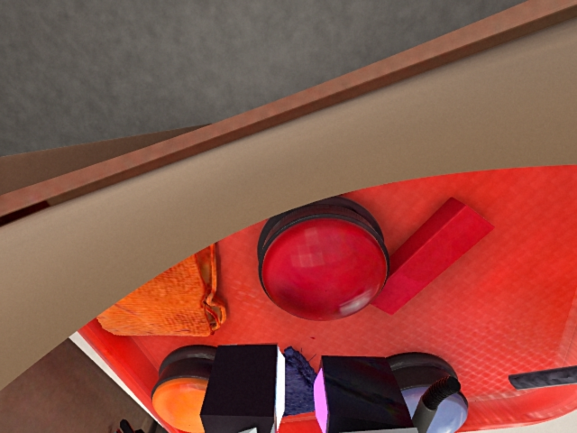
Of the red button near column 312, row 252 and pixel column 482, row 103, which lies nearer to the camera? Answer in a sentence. In the depth comparison of the red button near column 312, row 252 and pixel column 482, row 103, the closer one is pixel column 482, row 103.
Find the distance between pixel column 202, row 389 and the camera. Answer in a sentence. The z-distance from the camera to pixel column 202, row 389 is 17.8 centimetres.
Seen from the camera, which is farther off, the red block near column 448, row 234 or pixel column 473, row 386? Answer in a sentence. Between the red block near column 448, row 234 and pixel column 473, row 386, the greater distance from the camera belongs to pixel column 473, row 386.
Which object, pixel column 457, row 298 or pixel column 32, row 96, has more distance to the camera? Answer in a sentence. Between pixel column 457, row 298 and pixel column 32, row 96, the object deeper in the scene is pixel column 32, row 96.
